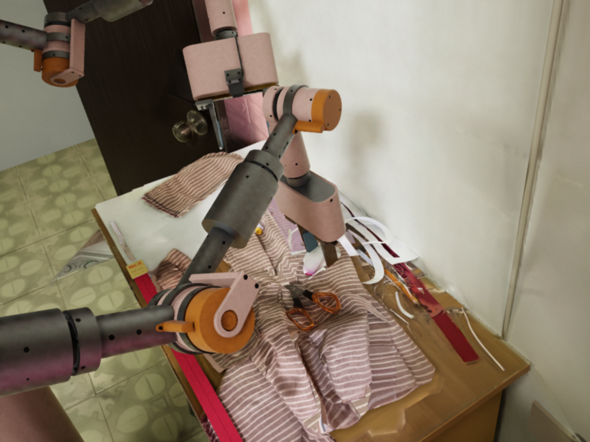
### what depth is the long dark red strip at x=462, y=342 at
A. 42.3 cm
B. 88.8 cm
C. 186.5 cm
B.

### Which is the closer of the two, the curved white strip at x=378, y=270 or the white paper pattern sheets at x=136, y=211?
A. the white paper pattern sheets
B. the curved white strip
B.

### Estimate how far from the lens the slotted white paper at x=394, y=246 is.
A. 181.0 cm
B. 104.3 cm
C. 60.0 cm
B.

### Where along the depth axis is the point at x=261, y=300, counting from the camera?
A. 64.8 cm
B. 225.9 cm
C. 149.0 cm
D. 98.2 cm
D.

